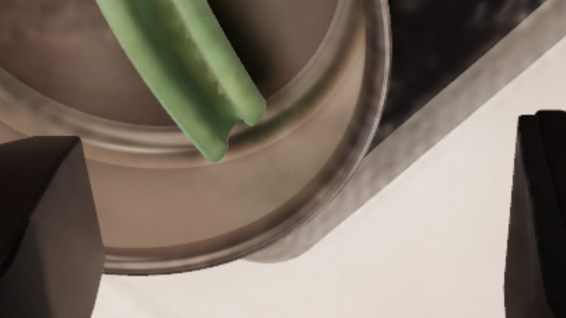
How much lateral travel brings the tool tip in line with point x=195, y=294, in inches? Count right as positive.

-1.2

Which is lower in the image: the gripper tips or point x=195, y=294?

point x=195, y=294

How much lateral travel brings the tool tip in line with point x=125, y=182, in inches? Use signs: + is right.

-1.5

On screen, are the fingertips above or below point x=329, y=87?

below

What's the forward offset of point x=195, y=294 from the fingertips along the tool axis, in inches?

2.9

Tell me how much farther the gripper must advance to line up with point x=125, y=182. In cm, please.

5.9

